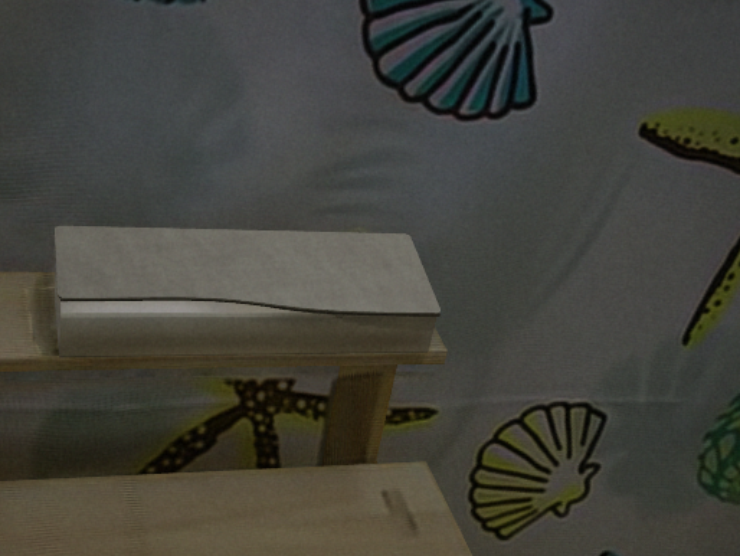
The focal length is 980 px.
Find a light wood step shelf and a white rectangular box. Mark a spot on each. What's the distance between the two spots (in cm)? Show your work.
Light wood step shelf: at (133, 540), depth ≈ 38.8 cm
White rectangular box: at (235, 297), depth ≈ 39.8 cm
Offset across the image ≈ 10.4 cm
Depth offset = 39.8 - 38.8 = 1.0 cm
Distance = sqrt(offset across the image^2 + depth offset^2) = sqrt(10.4^2 + 1.0^2) = 10.4 cm
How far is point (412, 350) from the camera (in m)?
0.427
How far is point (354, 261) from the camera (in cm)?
43.0
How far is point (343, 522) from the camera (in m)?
0.416
